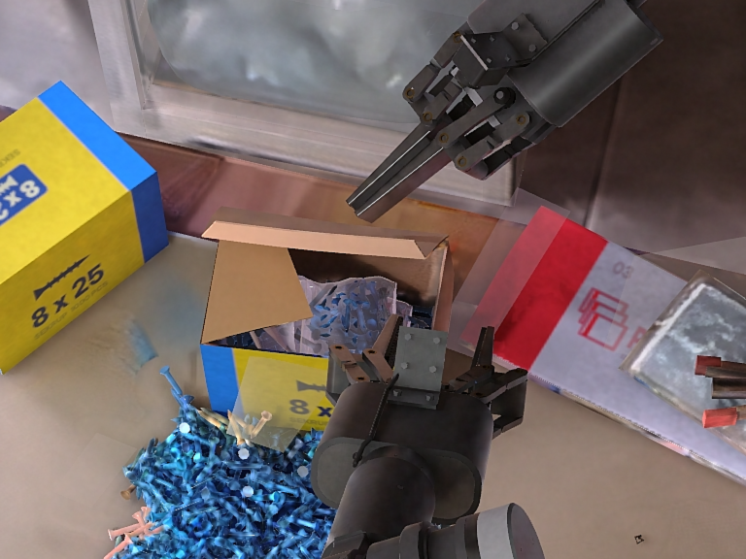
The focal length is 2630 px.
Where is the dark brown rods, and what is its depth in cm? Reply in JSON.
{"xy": [713, 368], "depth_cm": 166.7}
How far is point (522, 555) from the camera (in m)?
1.227
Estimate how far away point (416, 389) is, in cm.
145.0
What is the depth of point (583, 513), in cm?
165.9
